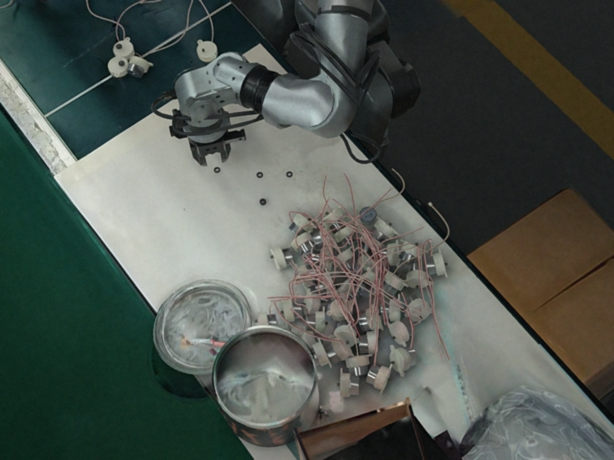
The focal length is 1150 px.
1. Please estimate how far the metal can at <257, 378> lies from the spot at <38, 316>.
1.1 feet
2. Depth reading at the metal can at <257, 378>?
4.8 feet
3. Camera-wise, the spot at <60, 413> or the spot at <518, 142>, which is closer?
The spot at <60, 413>
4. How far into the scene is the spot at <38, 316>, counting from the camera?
5.3 feet
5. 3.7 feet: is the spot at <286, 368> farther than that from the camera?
Yes
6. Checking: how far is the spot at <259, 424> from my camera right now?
4.6 feet
